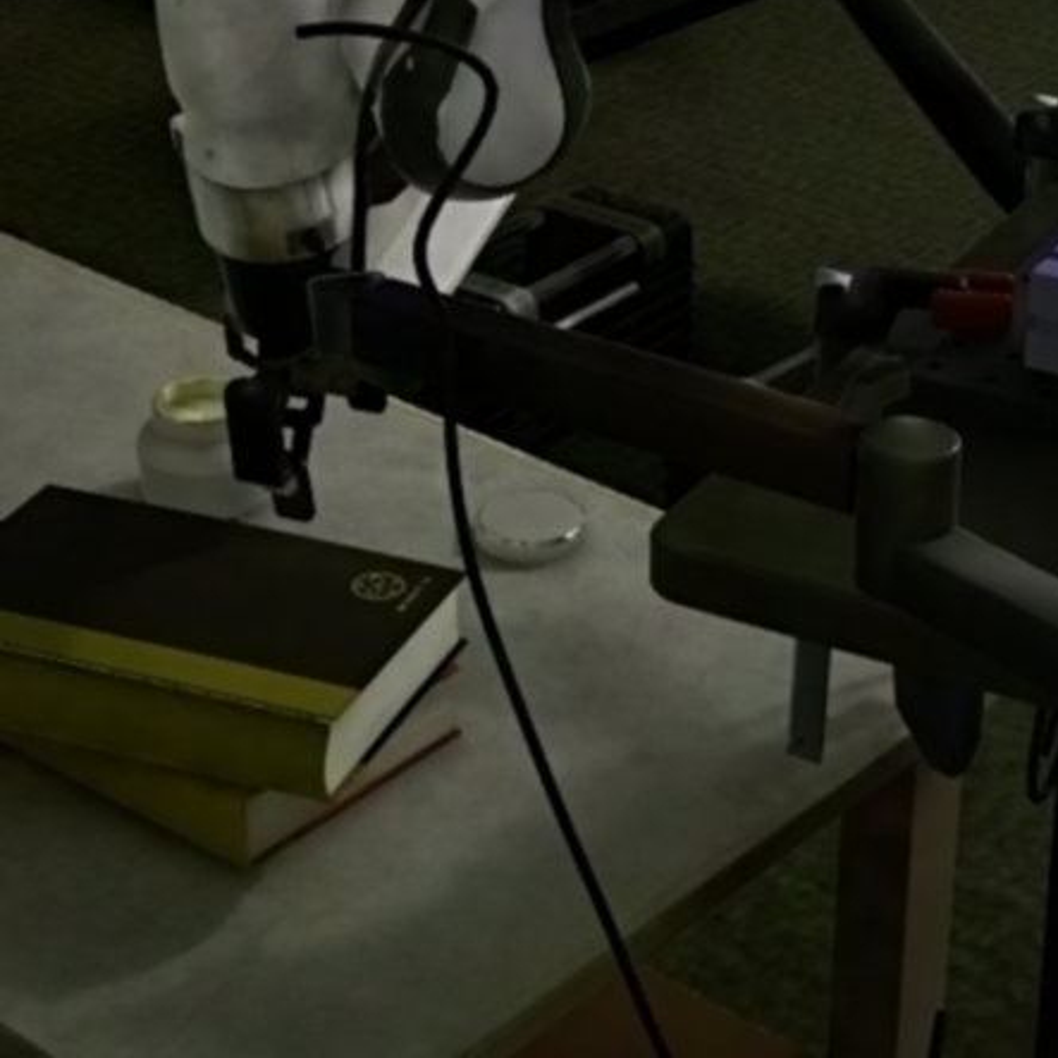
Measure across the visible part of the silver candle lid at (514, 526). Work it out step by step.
Physical span ≈ 6.3 cm
Endpoints: (475, 526), (586, 526)
Span in the image = 586 - 475 = 111 px
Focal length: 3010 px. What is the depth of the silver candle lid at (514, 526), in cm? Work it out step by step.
Distance = focal length * physical span / span in the image = 3010 * 6.3 / 111 = 170.8 cm
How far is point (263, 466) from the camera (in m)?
1.545
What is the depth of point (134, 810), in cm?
147.6
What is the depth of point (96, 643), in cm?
145.0
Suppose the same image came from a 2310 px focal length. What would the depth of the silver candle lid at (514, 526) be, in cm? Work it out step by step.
Distance = focal length * physical span / span in the image = 2310 * 6.3 / 111 = 131.1 cm
